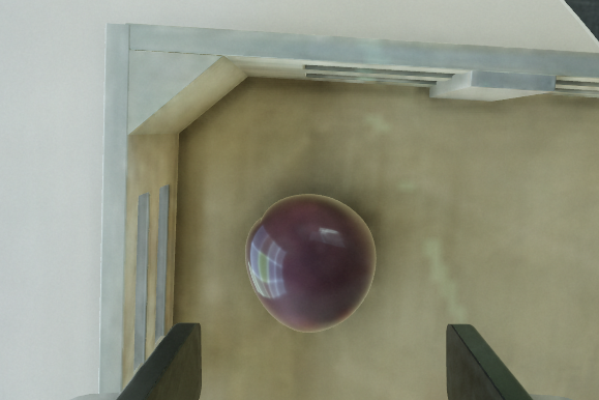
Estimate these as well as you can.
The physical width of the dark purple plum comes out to 5.1 cm.
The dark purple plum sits 14.0 cm from the camera.
